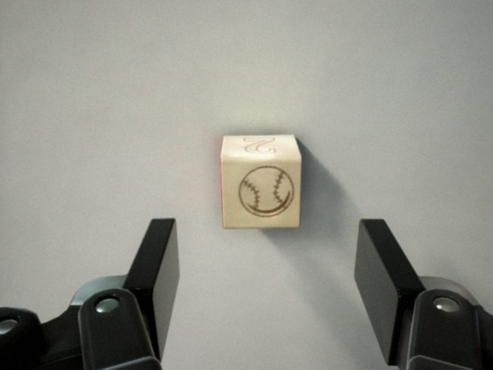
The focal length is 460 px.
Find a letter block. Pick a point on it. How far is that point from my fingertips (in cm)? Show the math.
Where the fingertips would meet: pixel (266, 241), depth ~ 14.3 cm
Letter block: pixel (268, 173), depth ~ 16.9 cm
Ahead = object depth - fingertip depth = 16.9 - 14.3 = 2.6 cm
Right of the fingertips ~ 0.2 cm
Down from the fingertips ~ -2.2 cm
Distance = sqrt(ahead**2 + right**2 + down**2) = sqrt(2.6**2 + 0.2**2 + (-2.2)**2) = 3.4 cm
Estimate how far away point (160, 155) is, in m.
0.20
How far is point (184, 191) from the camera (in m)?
0.21
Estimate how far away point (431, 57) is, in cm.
18.4
